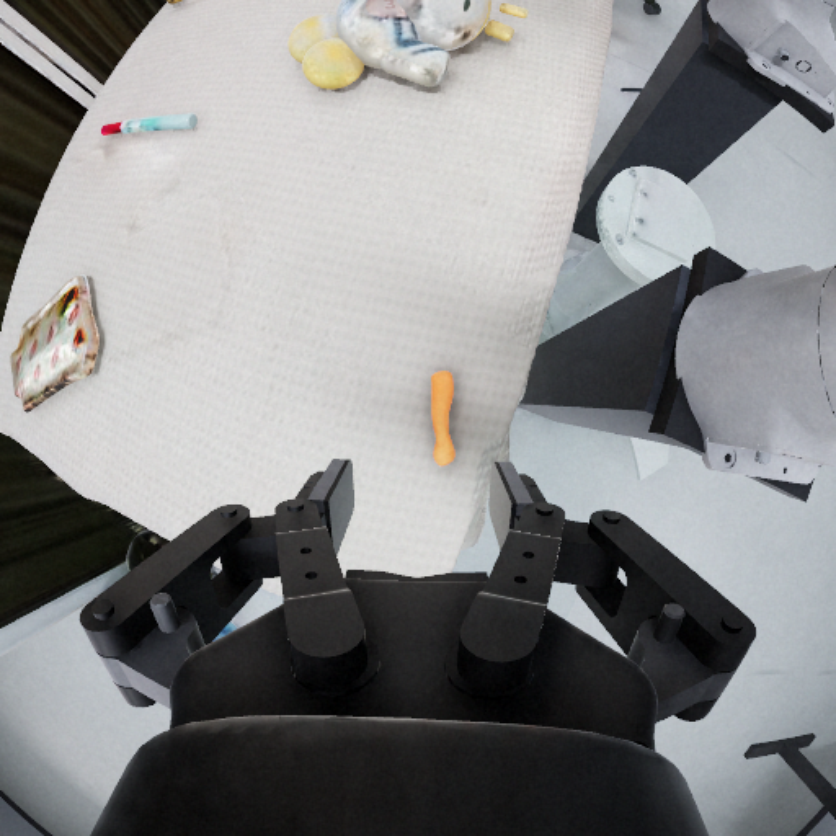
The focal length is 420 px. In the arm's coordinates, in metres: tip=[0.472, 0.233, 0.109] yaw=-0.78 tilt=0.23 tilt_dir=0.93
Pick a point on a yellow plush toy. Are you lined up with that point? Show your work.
Yellow plush toy: pixel (366, 36)
Going straight down, the gripper lands at: (431, 442)
Offset right in the picture ≈ -0.055 m
Offset up in the picture ≈ 0.347 m
Picture right, in the arm's axes = (cos(yaw), sin(yaw)) = (cos(-0.78), sin(-0.78)) = (0.711, -0.703)
Picture up, in the arm's axes = (-sin(yaw), cos(yaw)) = (0.703, 0.711)
Move = offset right × picture right + offset up × picture up = -0.055 × (0.711, -0.703) + 0.347 × (0.703, 0.711) = (0.205, 0.285) m
New position = tip + move = (0.472, 0.233) + (0.205, 0.285) = (0.677, 0.518) m
Distance to move = √(0.205² + 0.285²) = 0.351 m
Lined up (within 0.02 m)? 0.351 ≥ 0.02, so no
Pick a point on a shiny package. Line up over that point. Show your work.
Shiny package: pixel (69, 330)
Going straight down, the gripper lands at: (431, 442)
Offset right in the picture ≈ -0.362 m
Offset up in the picture ≈ 0.103 m
Picture right, in the arm's axes = (cos(yaw), sin(yaw)) = (cos(-0.78), sin(-0.78)) = (0.711, -0.703)
Picture up, in the arm's axes = (-sin(yaw), cos(yaw)) = (0.703, 0.711)
Move = offset right × picture right + offset up × picture up = -0.362 × (0.711, -0.703) + 0.103 × (0.703, 0.711) = (-0.185, 0.328) m
New position = tip + move = (0.472, 0.233) + (-0.185, 0.328) = (0.287, 0.561) m
Distance to move = √((-0.185)² + 0.328²) = 0.377 m
Lined up to begin with (within 0.02 m)? 0.377 ≥ 0.02, so no
